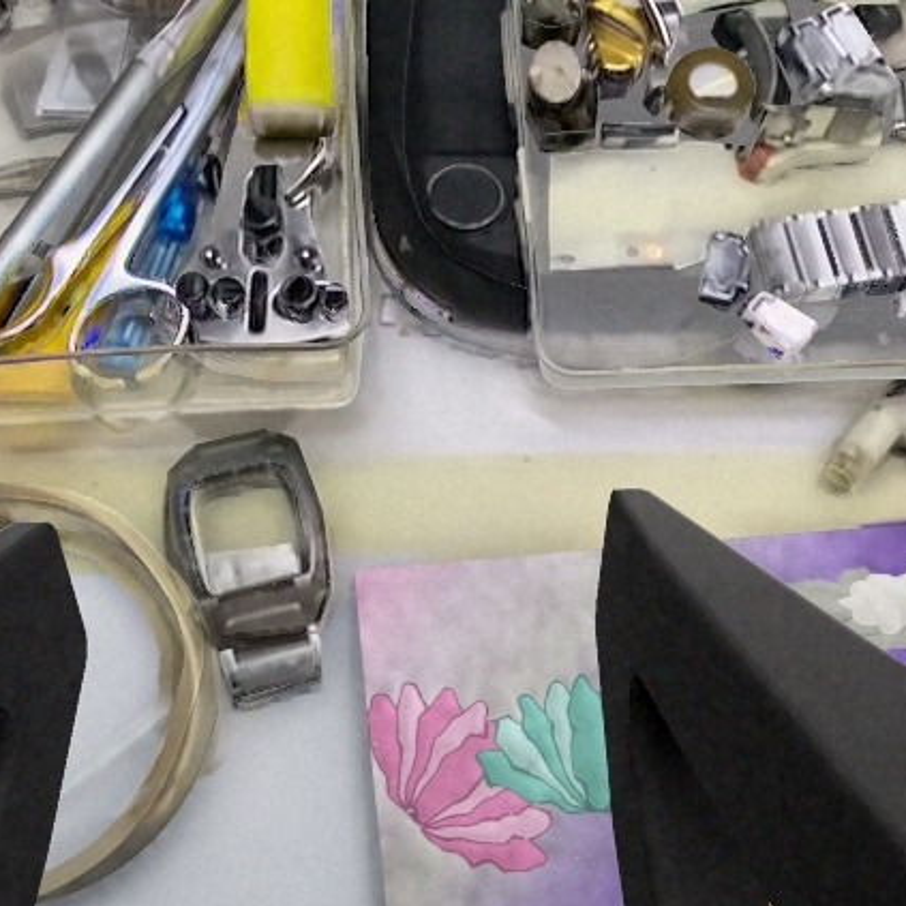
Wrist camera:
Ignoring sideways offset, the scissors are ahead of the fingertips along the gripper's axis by 195 millimeters.
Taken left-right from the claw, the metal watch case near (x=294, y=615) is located 23 millimeters to the left.
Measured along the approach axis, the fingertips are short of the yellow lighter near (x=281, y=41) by 197 millimeters.
